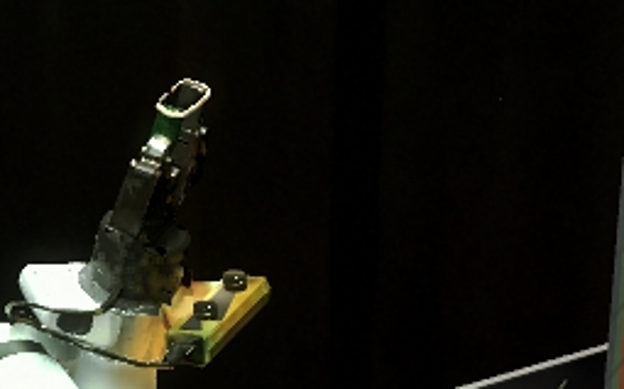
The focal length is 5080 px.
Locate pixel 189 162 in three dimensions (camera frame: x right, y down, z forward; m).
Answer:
(-0.099, -0.026, 4.110)

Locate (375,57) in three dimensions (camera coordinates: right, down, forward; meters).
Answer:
(0.060, -0.129, 4.786)

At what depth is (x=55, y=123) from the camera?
4.845 m

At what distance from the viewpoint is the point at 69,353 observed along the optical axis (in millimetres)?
4147

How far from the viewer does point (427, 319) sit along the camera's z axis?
15.802 ft

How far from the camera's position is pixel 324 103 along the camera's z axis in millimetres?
4656

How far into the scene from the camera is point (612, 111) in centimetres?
463.2

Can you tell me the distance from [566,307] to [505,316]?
6.6cm

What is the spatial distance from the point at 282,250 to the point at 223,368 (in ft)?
0.502

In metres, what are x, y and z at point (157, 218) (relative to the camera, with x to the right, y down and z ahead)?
(-0.125, 0.020, 4.103)

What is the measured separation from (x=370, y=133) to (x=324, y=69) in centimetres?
18.9

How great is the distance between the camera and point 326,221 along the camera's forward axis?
470.1 cm

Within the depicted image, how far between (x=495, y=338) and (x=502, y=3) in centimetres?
33.8

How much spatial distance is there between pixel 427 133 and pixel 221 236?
219 mm

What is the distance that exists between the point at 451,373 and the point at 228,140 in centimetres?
31.4

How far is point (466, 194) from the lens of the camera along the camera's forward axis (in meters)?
4.739

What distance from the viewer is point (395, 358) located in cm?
486.3

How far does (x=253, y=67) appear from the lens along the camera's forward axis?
15.419ft
